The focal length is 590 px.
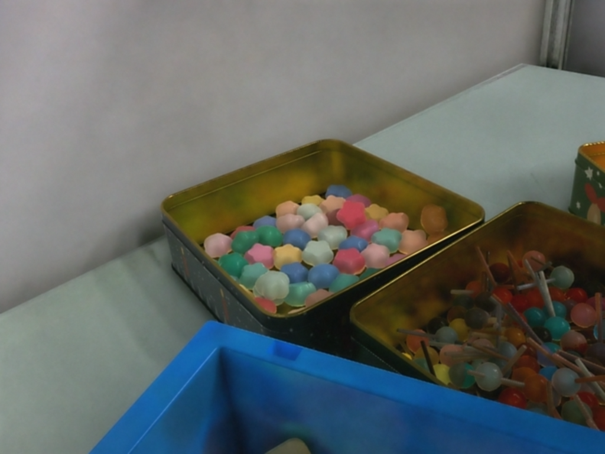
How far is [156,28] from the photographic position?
0.449m

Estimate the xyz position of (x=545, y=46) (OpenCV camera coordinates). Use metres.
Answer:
(0.339, -0.251, 0.820)

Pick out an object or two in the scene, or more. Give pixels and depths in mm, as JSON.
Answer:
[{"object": "puffy star", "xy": [274, 281], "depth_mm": 382}]

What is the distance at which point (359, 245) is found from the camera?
432 millimetres

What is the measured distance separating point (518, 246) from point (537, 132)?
0.800ft

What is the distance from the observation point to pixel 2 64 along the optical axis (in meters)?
0.388

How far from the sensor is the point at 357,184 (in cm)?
50.9

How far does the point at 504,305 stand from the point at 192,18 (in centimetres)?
31.9

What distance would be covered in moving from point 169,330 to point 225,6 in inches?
10.46

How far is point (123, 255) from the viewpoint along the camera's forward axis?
482 mm

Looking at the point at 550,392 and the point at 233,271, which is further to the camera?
the point at 233,271

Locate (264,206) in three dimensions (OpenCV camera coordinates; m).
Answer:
(-0.033, -0.017, 0.503)

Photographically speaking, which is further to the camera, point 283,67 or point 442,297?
point 283,67

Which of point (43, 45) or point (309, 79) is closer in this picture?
point (43, 45)

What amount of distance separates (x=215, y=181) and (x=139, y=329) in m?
0.131

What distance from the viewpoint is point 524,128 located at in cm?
61.5

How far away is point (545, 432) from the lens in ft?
0.562

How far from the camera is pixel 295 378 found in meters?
0.204
